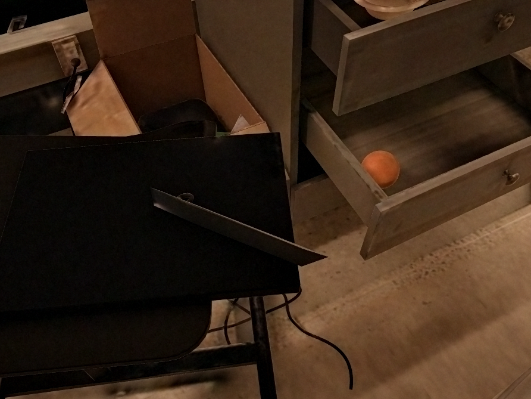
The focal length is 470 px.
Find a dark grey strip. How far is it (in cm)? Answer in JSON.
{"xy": [239, 231], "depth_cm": 55.4}
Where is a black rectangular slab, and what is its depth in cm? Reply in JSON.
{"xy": [81, 203], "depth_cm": 60.8}
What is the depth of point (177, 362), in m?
1.072
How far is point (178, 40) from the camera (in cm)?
133.4
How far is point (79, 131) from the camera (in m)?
1.223
